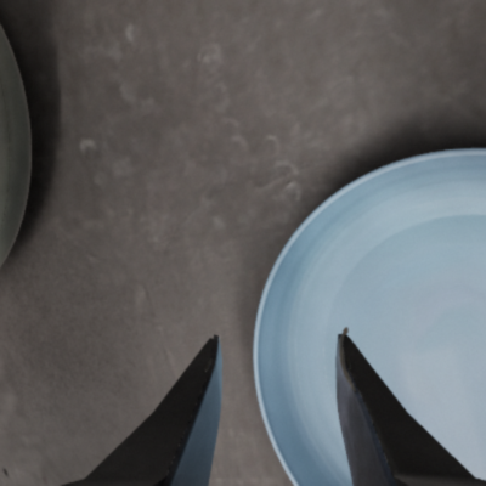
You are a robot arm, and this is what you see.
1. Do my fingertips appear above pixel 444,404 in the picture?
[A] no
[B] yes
[B]
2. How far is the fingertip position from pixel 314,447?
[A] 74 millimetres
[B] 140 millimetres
[B]
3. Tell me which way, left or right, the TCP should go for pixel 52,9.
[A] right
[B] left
[B]
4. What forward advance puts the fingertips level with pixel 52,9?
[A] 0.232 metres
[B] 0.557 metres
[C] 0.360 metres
[A]
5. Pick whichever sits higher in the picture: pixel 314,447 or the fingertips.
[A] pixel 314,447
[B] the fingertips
[B]
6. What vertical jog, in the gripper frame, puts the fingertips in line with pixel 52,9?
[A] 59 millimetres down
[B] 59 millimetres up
[B]
